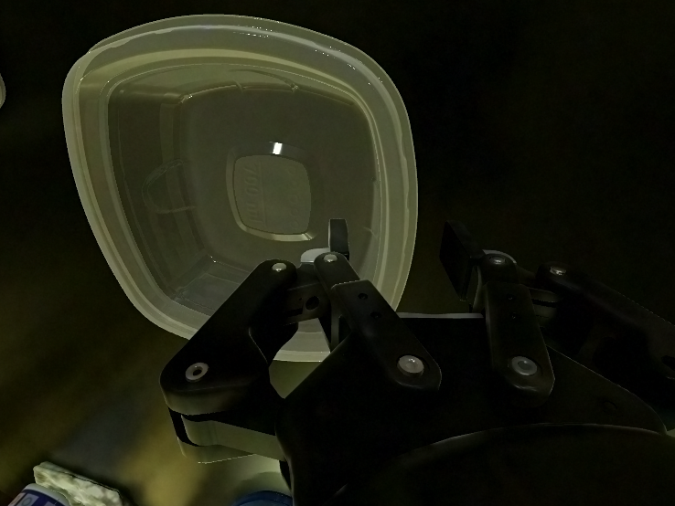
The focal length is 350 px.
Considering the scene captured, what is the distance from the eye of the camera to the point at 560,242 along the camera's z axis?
0.640ft

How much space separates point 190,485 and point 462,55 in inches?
21.35

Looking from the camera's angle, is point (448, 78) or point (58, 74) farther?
point (58, 74)

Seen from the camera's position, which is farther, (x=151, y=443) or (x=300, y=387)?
(x=151, y=443)

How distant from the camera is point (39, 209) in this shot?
0.28 m

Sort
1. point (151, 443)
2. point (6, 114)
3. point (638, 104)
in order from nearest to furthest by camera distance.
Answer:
point (638, 104) < point (6, 114) < point (151, 443)

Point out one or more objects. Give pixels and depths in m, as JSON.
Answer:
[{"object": "mottled cloth", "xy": [102, 495], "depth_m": 0.494}, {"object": "blue plastic container", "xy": [275, 499], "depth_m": 0.391}]

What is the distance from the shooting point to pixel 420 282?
228 millimetres

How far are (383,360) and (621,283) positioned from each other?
194mm

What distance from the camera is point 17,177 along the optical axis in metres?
0.27

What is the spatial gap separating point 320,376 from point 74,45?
24.8cm

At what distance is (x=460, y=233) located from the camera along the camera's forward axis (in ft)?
0.50

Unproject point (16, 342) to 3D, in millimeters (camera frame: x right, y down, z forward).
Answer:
(-349, 98, 377)

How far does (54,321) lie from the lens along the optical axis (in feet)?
1.12

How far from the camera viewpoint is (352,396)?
77mm

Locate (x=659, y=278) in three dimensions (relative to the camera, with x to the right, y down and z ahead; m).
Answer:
(0.178, 0.014, 0.192)

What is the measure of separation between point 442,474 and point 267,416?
5.0 centimetres

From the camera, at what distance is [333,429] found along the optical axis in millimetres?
70
